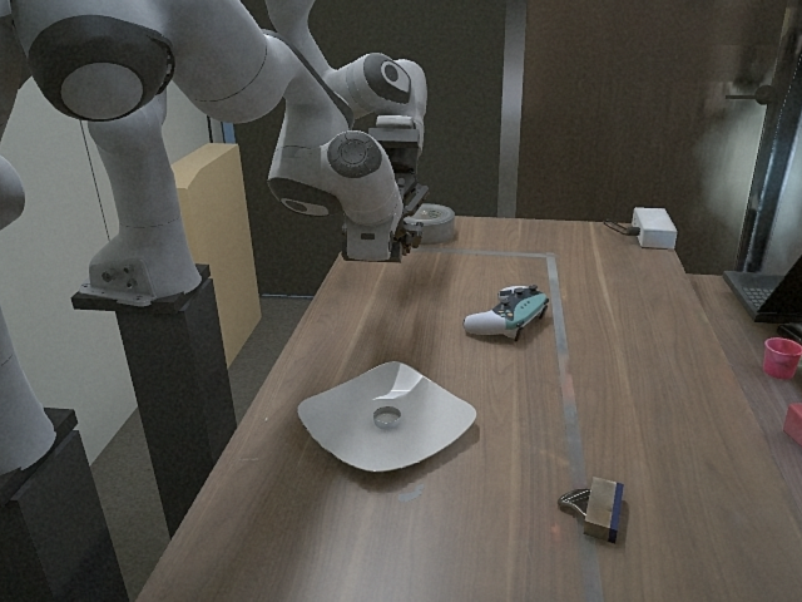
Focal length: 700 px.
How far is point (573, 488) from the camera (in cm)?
88.0
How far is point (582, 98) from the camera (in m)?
2.686
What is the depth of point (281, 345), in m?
2.873
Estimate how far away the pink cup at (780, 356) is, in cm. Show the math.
Real span: about 8.0 cm
Edges: (774, 377), (786, 339)
Span in the image = sqrt((786 - 774)^2 + (377 - 339)^2) = 40 px
Distance from the camera = focal length * real span / span in the image = 700 * 8.0 / 40 = 140.0 cm
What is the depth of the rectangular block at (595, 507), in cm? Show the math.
Real span: about 7.4 cm
Edges: (559, 498), (620, 514)
Span in the image = sqrt((620 - 559)^2 + (514 - 498)^2) = 63 px
Distance from the camera = focal length * real span / span in the image = 700 * 7.4 / 63 = 82.2 cm
